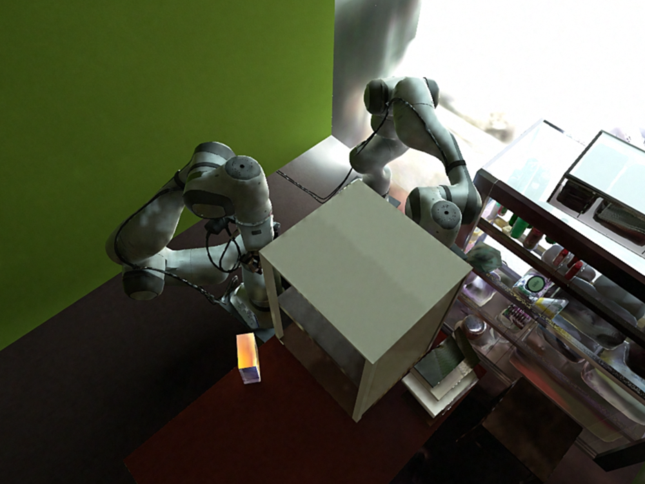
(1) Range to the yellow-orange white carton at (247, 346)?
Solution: About 1.159 m
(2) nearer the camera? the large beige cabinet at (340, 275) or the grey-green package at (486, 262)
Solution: The large beige cabinet
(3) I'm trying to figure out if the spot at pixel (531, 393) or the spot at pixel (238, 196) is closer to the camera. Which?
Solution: The spot at pixel (238, 196)
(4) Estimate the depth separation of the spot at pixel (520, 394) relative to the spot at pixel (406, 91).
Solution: About 0.436 m
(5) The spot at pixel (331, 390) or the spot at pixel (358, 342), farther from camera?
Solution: The spot at pixel (331, 390)
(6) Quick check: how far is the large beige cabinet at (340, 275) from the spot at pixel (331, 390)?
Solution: About 0.432 m
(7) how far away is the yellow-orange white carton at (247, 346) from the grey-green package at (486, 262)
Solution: About 0.969 m
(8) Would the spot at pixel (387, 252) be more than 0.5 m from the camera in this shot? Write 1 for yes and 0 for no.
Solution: 1
